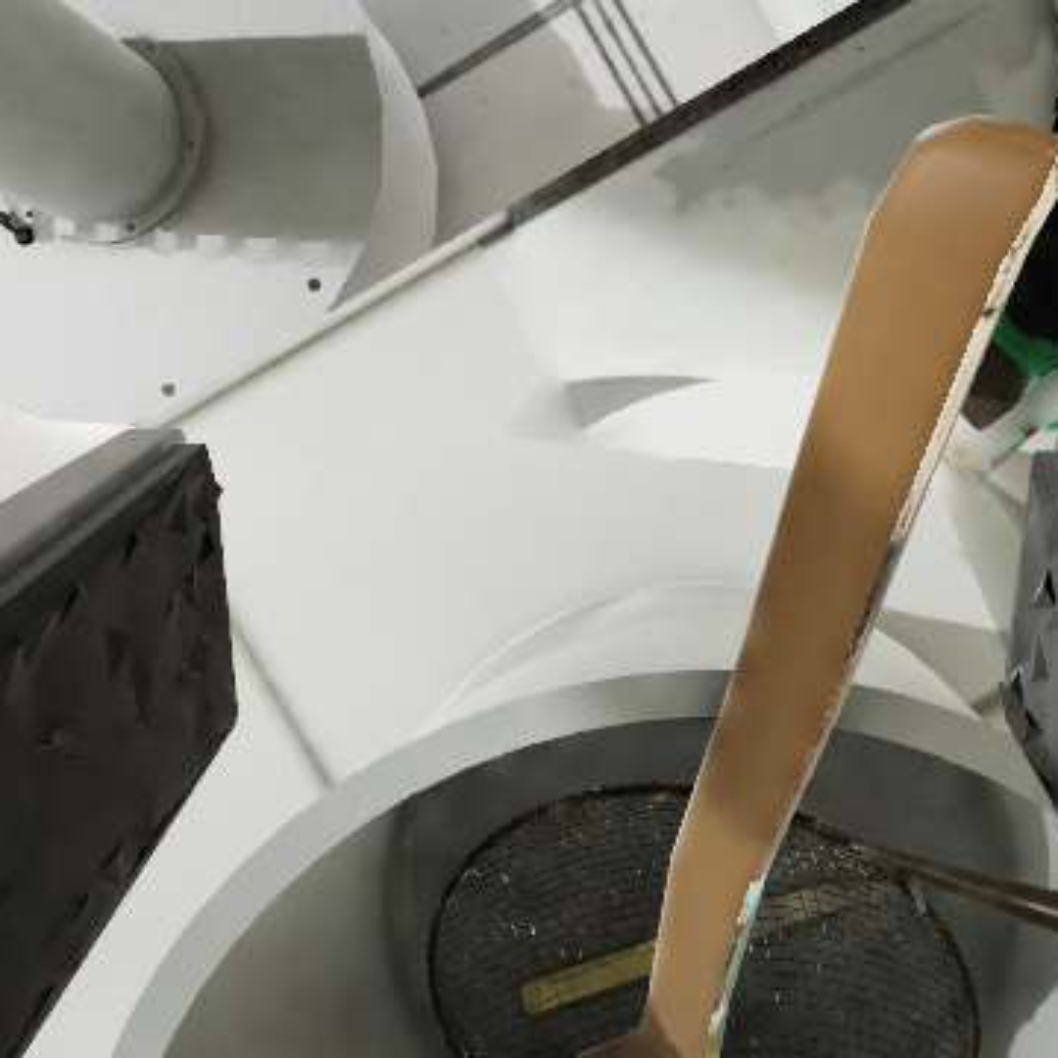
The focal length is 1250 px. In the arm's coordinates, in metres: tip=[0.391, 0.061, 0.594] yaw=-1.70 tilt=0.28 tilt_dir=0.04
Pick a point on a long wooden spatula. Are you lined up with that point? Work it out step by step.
Long wooden spatula: at (877, 436)
Going straight down, the gripper lands at: (692, 478)
Error right in the picture: about 0.036 m
Error up in the picture: about 0.014 m
Picture right, in the arm's axes = (cos(yaw), sin(yaw)) = (cos(-1.70), sin(-1.70)) = (-0.129, -0.992)
Picture up, in the arm's axes = (-sin(yaw), cos(yaw)) = (0.992, -0.129)
Move = error right * picture right + error up * picture up = 0.036 * (-0.129, -0.992) + 0.014 * (0.992, -0.129) = (0.009, -0.038) m
Goal = tip + move = (0.391, 0.061) + (0.009, -0.038) = (0.400, 0.023) m
Distance to move = sqrt(0.009^2 + (-0.038)^2) = 0.039 m
Lined up (within 0.02 m)? 0.039 >= 0.02, so no
